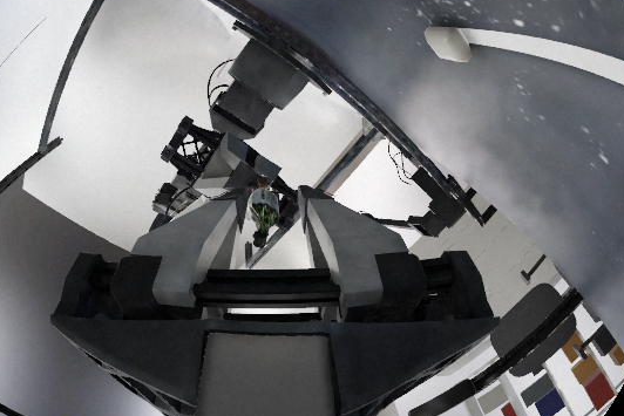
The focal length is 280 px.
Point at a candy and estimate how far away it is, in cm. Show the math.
Position in the image: (269, 215)
Opposite edges: (248, 213), (278, 208)
Size in pixels = sqrt((278 - 248)**2 + (213 - 208)**2) = 30 px
Real size ~ 1.8 cm
Depth = focal length * real size / size in pixels = 280 * 1.8 / 30 = 16.8 cm
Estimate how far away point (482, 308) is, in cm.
6.7
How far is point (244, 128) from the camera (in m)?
0.514
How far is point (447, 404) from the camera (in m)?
0.213
